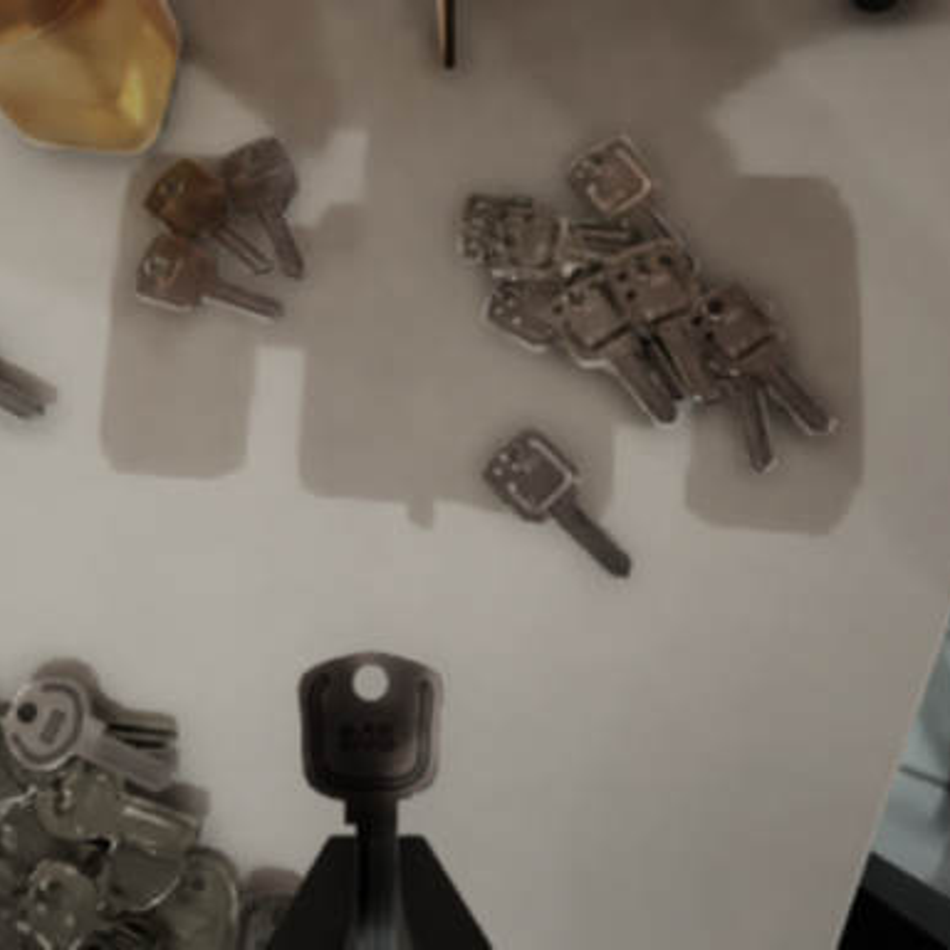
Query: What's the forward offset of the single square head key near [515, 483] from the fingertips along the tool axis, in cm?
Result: 9.2 cm.
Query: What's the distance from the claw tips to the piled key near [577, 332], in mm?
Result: Approximately 138 mm.
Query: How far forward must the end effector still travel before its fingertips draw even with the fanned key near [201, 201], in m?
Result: The fanned key near [201, 201] is 0.138 m ahead.
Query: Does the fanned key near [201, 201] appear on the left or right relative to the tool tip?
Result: Left, that's it.
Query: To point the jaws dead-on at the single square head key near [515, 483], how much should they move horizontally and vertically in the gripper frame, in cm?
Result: The in-plane displacement from the gripper axis to the single square head key near [515, 483] amounts to 3.8 cm right and 3.3 cm up.
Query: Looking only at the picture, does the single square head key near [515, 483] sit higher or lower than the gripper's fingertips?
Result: The single square head key near [515, 483] is higher in the picture.
